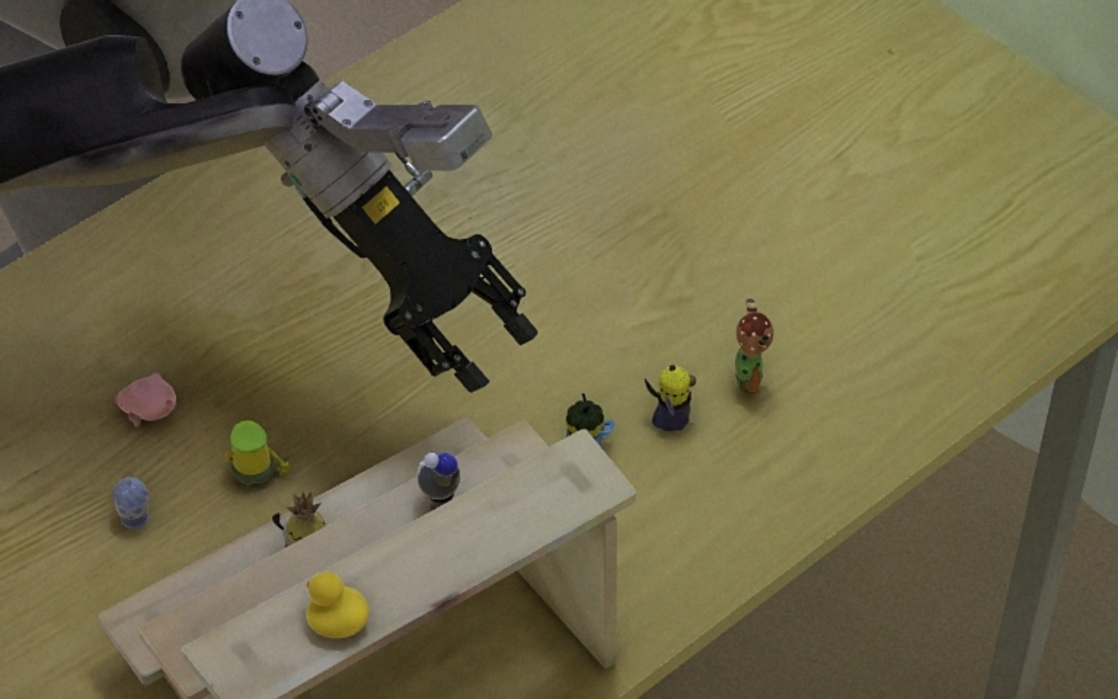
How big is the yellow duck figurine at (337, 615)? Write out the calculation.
Actual span: about 3.6 cm
Endpoints: (337, 576), (337, 637)
Span in pixels = 637 - 576 = 61 px
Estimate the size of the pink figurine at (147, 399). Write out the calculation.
Actual span: about 3.8 cm
Endpoints: (124, 411), (171, 388)
Span in pixels = sqrt((171 - 124)^2 + (411 - 388)^2) = 52 px
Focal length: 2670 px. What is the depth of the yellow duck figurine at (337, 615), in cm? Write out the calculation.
Distance = focal length * actual span / span in pixels = 2670 * 3.6 / 61 = 157.6 cm
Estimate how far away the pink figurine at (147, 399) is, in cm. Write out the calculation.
Distance = focal length * actual span / span in pixels = 2670 * 3.8 / 52 = 195.1 cm
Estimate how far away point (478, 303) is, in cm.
200.4
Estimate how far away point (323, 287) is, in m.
2.014
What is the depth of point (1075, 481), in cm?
235.8
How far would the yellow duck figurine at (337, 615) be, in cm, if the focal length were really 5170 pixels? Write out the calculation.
Distance = focal length * actual span / span in pixels = 5170 * 3.6 / 61 = 305.1 cm
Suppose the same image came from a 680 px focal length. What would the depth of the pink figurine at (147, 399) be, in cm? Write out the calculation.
Distance = focal length * actual span / span in pixels = 680 * 3.8 / 52 = 49.7 cm
